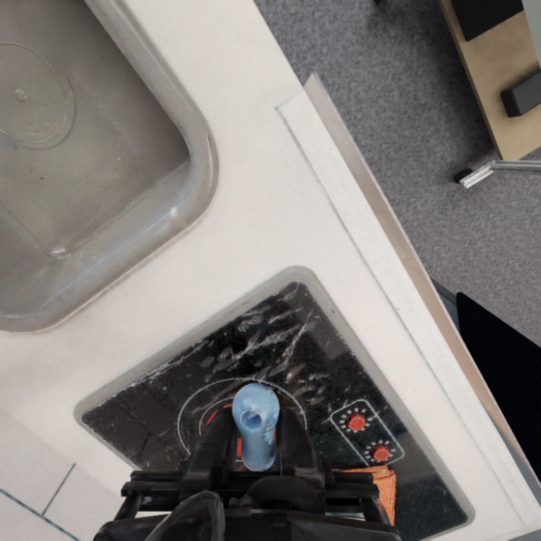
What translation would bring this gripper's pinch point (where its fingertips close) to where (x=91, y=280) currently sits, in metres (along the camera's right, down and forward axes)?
(-0.094, -0.080, 0.005)

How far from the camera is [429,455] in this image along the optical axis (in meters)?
0.221

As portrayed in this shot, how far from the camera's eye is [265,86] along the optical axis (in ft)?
0.459

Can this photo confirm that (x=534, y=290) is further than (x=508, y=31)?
Yes

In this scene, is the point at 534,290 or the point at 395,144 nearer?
the point at 395,144

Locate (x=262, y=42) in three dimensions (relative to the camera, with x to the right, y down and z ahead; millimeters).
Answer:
(-4, -102, 134)

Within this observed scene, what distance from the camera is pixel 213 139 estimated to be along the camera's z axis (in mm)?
146

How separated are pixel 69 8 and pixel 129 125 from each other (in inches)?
2.72

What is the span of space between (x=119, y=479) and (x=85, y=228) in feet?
0.649

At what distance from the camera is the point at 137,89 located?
0.195m

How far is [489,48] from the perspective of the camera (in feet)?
1.961

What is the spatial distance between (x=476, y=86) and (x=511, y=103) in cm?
7.7

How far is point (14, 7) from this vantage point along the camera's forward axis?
0.180 metres

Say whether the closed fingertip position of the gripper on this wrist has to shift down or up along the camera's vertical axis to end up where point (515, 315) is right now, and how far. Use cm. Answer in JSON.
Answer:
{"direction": "down", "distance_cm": 5.1}

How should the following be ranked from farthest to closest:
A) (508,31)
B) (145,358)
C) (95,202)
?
(508,31) > (95,202) > (145,358)

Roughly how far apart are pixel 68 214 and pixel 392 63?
2.490ft

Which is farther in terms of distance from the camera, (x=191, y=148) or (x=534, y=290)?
(x=534, y=290)

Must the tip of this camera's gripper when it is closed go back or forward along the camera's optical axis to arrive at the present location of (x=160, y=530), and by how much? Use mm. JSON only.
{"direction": "back", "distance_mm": 99}

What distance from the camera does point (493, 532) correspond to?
261mm

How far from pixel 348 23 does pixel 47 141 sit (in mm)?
713

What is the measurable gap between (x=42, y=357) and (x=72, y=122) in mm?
158

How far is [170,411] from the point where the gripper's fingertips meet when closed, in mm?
75

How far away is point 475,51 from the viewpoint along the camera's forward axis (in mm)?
599

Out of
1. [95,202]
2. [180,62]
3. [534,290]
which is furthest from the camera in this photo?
[534,290]

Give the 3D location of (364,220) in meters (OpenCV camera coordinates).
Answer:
(0.051, -0.027, 0.163)

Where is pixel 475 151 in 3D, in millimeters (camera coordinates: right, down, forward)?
(514, -299, 747)

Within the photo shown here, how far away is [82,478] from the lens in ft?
0.746
